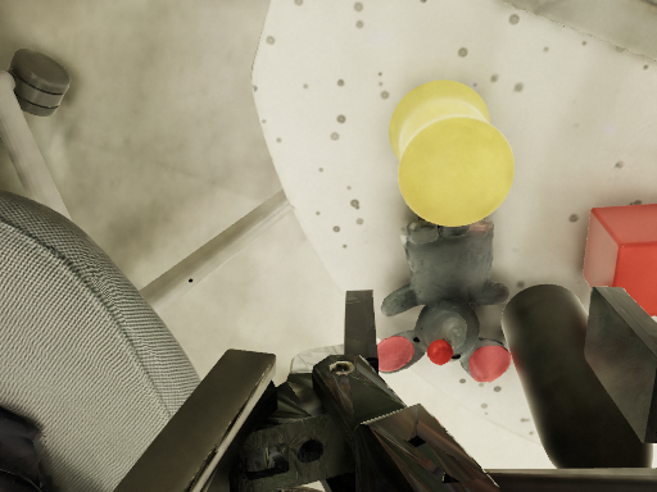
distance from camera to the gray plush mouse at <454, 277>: 22 cm.
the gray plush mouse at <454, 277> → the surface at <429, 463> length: 14 cm.
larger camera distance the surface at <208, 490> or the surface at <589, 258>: The surface at <589, 258>.
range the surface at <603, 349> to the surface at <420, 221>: 7 cm.
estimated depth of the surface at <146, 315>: 41 cm.
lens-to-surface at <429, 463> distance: 9 cm.
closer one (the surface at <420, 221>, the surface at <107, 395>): The surface at <420, 221>.
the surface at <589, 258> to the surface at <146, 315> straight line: 29 cm.
